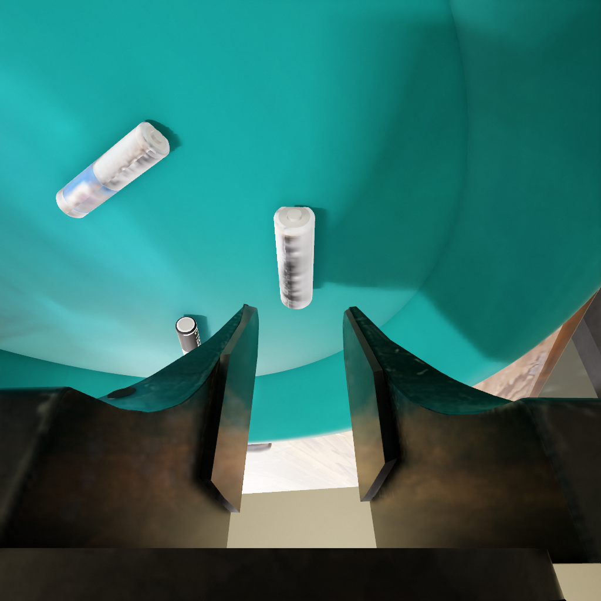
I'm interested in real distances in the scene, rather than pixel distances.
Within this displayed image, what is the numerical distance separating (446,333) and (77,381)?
0.24 meters

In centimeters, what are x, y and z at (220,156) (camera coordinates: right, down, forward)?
(-2.4, -4.4, 11.9)

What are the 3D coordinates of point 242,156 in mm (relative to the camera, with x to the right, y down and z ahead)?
(-18, -44, 119)

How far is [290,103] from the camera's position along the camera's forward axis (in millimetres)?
104

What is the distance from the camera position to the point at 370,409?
9.4 centimetres

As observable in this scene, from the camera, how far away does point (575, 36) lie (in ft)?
0.22

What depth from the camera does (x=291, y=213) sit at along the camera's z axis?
0.13m

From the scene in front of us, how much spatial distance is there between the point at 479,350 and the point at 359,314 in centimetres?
6.0

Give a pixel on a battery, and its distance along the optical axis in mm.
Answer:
(292, 247), 136 mm

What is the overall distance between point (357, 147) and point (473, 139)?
33 mm

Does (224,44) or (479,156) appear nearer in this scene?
(224,44)

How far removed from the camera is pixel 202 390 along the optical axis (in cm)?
8.0

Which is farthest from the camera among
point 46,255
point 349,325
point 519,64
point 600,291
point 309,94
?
point 600,291

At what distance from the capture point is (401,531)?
3.20 inches

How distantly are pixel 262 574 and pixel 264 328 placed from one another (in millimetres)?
186

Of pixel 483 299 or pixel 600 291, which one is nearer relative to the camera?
pixel 483 299

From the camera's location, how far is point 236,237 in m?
0.15

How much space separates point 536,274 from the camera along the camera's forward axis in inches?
4.64
